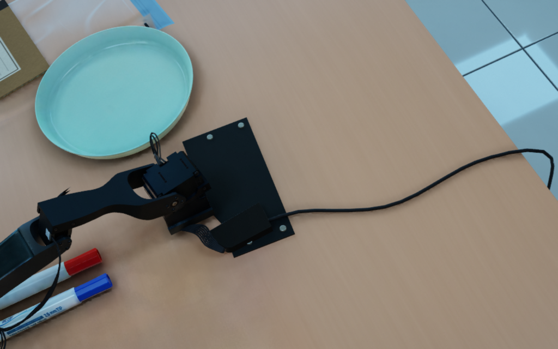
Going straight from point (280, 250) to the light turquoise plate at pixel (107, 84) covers 30.3 cm.
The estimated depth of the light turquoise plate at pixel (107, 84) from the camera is 92.9 cm.
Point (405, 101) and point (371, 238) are 16.5 cm apart.
